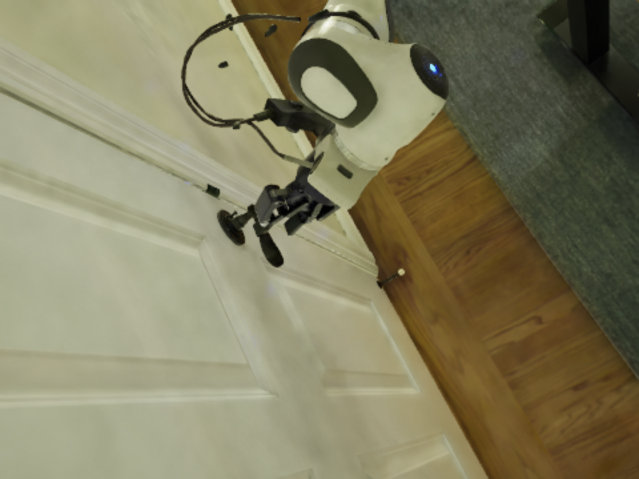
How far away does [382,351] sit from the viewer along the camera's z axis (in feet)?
4.860

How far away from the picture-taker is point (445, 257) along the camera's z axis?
1859 millimetres

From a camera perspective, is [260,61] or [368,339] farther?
[260,61]

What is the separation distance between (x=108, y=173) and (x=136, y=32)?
0.513m

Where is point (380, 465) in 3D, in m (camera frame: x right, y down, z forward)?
(0.096, 0.361, 1.091)

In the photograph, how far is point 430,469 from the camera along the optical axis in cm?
129.5

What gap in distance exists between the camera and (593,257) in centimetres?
171.7

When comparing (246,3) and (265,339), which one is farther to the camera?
(246,3)

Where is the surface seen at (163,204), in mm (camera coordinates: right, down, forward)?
(-208, -47, 893)

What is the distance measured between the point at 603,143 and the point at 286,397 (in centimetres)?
124.1

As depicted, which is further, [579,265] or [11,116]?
[579,265]

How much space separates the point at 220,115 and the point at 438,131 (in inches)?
30.08

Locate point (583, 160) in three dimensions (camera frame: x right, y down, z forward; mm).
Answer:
(675, -203, 1769)

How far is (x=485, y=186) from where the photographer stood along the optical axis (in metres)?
1.856

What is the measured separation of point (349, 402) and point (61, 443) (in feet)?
2.171

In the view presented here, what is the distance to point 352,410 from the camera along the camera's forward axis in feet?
3.569

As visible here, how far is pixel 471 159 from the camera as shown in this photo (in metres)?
1.884

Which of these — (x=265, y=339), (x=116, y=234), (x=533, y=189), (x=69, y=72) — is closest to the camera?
(x=116, y=234)

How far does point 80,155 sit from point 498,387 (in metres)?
1.308

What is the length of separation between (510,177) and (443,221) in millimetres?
208

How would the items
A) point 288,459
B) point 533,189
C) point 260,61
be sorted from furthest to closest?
point 260,61, point 533,189, point 288,459

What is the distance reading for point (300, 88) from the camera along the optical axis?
771mm

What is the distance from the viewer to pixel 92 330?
60.2 centimetres
